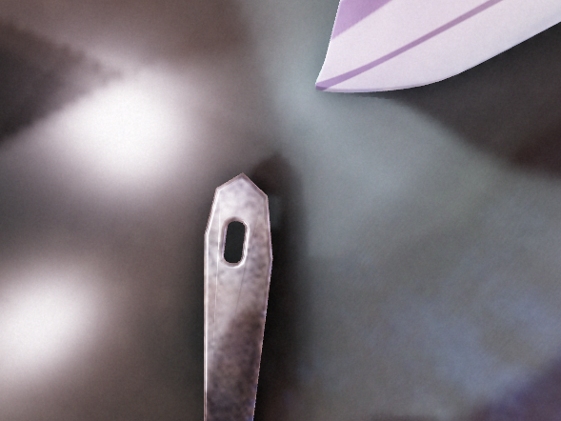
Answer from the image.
The metal spatula at <244, 296> and the surface at <136, 375> sit about 58 millimeters from each other.
The depth at the metal spatula at <244, 296> is 85 millimeters.
The depth at the surface at <136, 375> is 101 millimeters.
The distance of the surface at <257, 345> from the surface at <532, 142> is about 107 millimeters.
